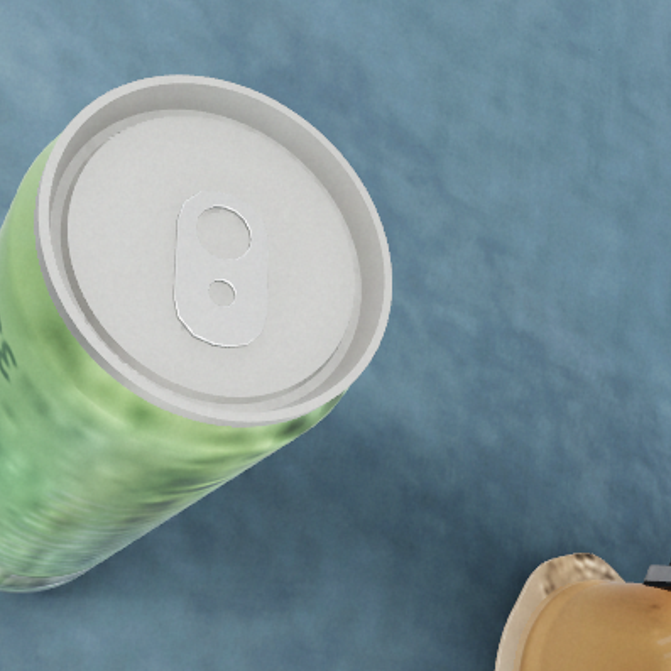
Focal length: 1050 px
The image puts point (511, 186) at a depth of 39 centimetres.
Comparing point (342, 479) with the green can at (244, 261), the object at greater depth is point (342, 479).
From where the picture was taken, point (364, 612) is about 30 centimetres away.
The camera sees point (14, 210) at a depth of 15 centimetres.
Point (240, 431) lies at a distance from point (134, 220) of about 3 centimetres.
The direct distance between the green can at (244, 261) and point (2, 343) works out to 4 centimetres.
